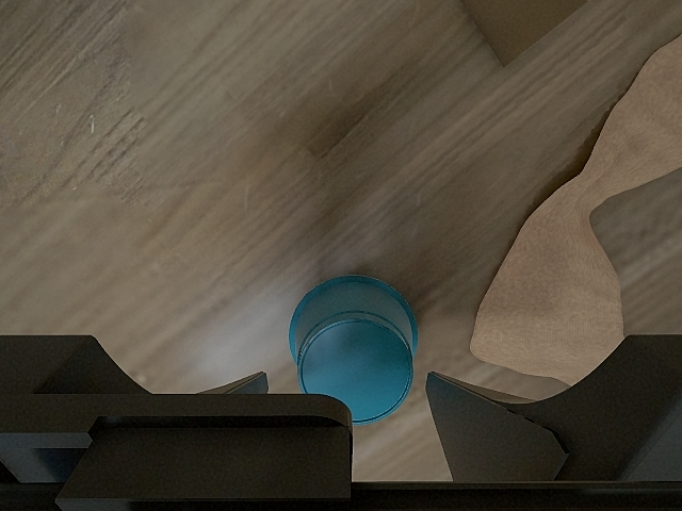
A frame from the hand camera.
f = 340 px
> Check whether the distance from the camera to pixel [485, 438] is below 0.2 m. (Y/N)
Y.
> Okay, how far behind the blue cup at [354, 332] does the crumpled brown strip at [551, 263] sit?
0.024 m.
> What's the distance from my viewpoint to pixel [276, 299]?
0.198 m.
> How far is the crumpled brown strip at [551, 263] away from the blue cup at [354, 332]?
0.113 m.
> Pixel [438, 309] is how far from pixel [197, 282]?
0.141 m.
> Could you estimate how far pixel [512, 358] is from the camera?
0.198 m.
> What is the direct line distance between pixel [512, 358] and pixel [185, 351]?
0.193 m.
